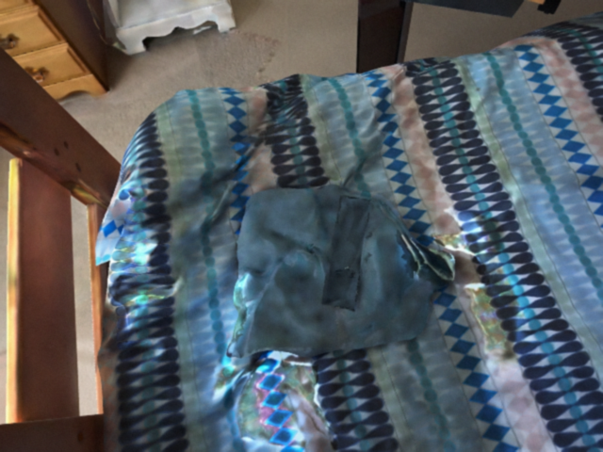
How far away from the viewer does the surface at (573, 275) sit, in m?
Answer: 0.684 m.
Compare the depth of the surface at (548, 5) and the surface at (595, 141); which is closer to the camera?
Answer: The surface at (595, 141) sits closer.
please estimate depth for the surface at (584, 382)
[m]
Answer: Approximately 0.622 m.
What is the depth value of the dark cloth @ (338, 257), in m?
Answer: 0.714 m.
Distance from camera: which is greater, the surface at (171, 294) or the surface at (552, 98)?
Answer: That would be the surface at (552, 98).
